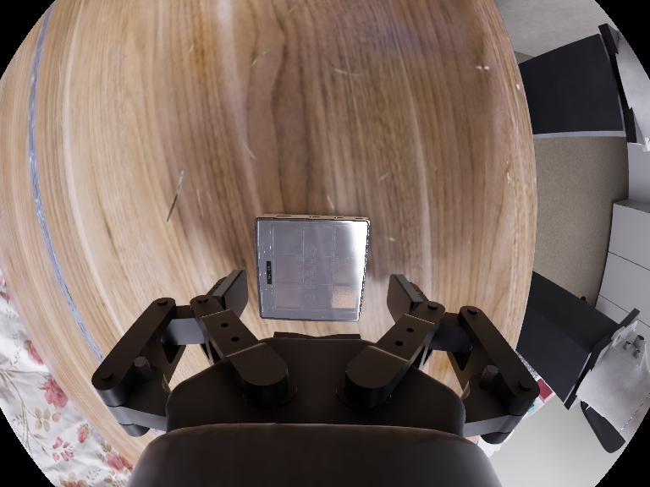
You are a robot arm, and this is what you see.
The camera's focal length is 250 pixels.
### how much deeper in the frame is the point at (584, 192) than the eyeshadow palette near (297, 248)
860 millimeters.

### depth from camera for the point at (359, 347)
78 millimeters.

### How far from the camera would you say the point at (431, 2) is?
110 millimeters.

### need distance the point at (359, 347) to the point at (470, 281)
137 millimeters.

